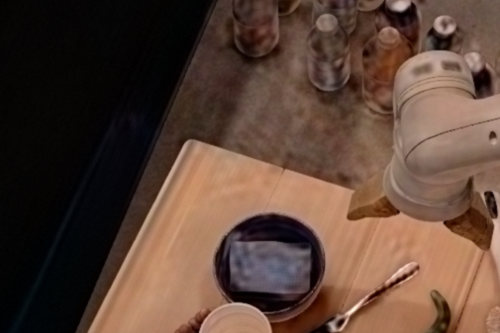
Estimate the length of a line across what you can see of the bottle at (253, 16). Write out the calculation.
Real size ~ 8.3 cm
Opposite edges: (232, 17), (278, 16)
Size in the image = sqrt((278 - 232)**2 + (17 - 16)**2) = 46 px
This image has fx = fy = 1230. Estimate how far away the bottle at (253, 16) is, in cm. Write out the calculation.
Distance = focal length * real size / size in the image = 1230 * 8.3 / 46 = 221.9 cm
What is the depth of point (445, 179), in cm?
116.9
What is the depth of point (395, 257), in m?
1.62
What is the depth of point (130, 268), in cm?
164.1
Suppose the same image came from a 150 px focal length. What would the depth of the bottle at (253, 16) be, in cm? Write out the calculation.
Distance = focal length * real size / size in the image = 150 * 8.3 / 46 = 27.1 cm
